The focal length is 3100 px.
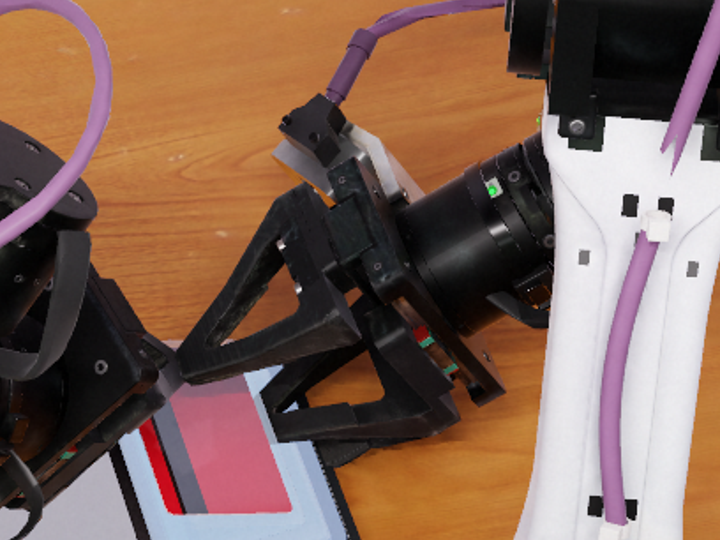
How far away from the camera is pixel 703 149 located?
0.915 metres

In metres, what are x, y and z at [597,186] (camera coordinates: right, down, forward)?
(0.070, -0.025, 0.922)

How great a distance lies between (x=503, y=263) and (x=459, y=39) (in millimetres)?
252

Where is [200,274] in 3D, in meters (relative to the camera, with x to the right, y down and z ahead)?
(-0.068, 0.002, 1.313)

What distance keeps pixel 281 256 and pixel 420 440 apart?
0.367ft

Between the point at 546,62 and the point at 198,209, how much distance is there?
223 millimetres

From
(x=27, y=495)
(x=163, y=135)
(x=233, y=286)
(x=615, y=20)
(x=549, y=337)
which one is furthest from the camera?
(x=163, y=135)

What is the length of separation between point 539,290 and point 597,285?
0.240 m

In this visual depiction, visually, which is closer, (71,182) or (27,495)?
(71,182)

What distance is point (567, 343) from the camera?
0.945m

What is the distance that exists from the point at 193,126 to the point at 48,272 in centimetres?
34.6

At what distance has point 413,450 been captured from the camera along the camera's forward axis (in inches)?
49.48

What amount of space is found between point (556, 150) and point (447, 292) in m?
0.262

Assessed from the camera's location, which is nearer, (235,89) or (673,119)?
(673,119)

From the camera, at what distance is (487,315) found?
118.8 cm

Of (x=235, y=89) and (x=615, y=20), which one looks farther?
(x=235, y=89)

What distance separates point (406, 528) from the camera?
1232mm

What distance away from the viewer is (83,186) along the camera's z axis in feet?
3.435

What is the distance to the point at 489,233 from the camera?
3.849 ft

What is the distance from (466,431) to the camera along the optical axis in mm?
1264

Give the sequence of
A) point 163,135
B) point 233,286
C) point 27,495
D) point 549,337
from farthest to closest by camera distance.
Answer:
point 163,135 → point 233,286 → point 27,495 → point 549,337

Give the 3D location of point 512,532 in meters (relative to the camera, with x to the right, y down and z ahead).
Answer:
(0.061, 0.104, 1.233)

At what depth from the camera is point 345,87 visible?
124.0 centimetres
